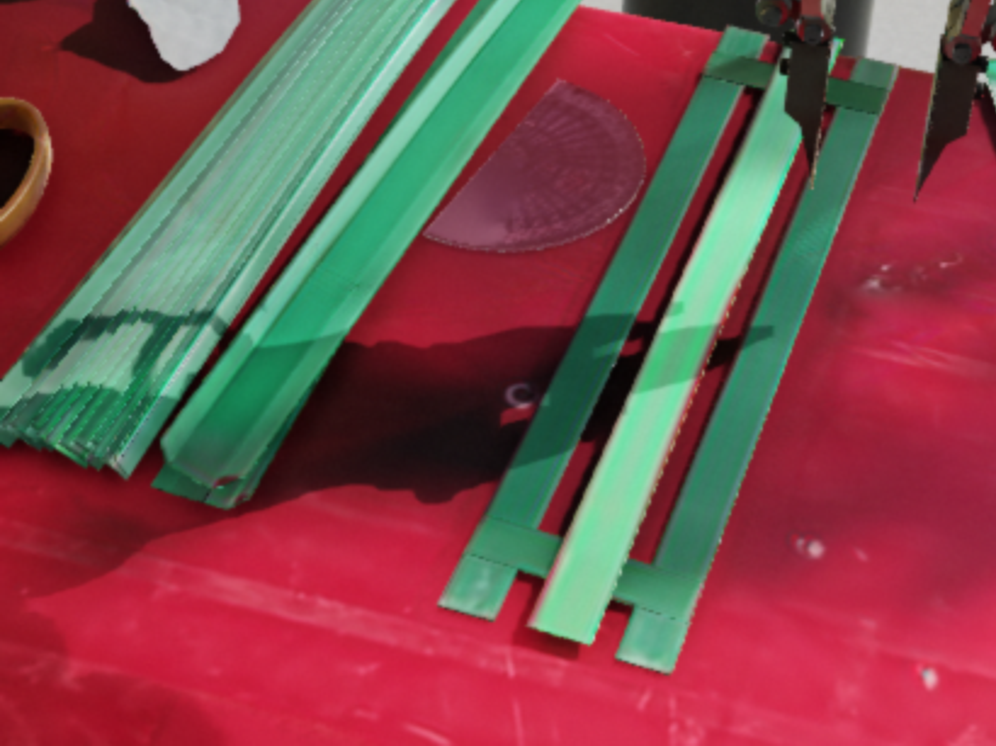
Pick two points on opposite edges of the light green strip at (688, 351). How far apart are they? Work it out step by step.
True size: about 2.0 cm
Endpoints: (653, 336), (708, 360)
Size in pixels = sqrt((708 - 653)^2 + (360 - 336)^2) = 60 px
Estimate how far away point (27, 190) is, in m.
0.69
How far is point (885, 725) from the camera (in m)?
0.56
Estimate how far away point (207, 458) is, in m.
0.61
